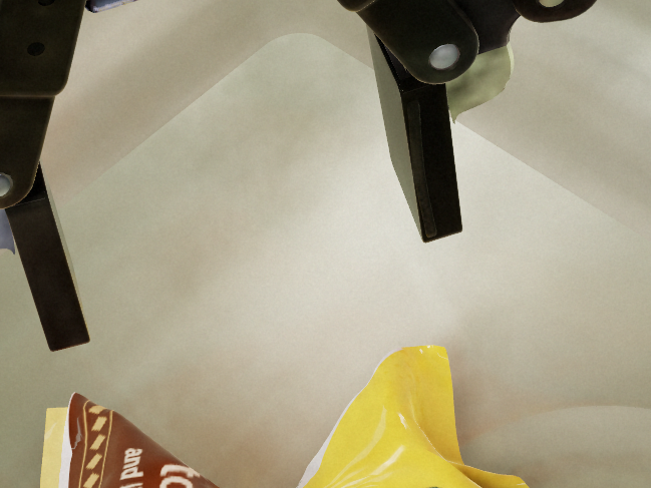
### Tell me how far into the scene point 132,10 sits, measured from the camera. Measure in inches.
It's about 20.6in away.

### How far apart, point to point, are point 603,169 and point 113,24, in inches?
4.9in or so.

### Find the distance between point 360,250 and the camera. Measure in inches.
Looks like 18.8in.

